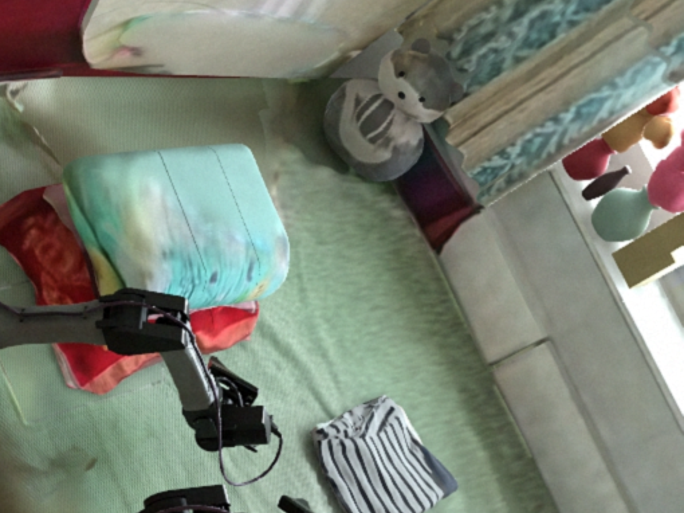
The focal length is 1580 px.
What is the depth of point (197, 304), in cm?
290.2
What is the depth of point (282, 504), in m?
2.673
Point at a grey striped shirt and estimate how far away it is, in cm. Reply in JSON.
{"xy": [385, 496], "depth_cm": 330.4}
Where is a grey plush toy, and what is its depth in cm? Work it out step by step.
Pixel: (374, 140)
Endpoints: (343, 159), (443, 59)
Span in pixels = √((443 − 343)² + (159 − 59)²) = 141 px
Physical span ≈ 33.1 cm
Distance = focal length × physical span ÷ span in pixels = 1580 × 33.1 ÷ 141 = 370.9 cm
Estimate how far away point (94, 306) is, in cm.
253.9
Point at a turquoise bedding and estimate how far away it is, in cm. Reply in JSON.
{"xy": [217, 231], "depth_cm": 293.3}
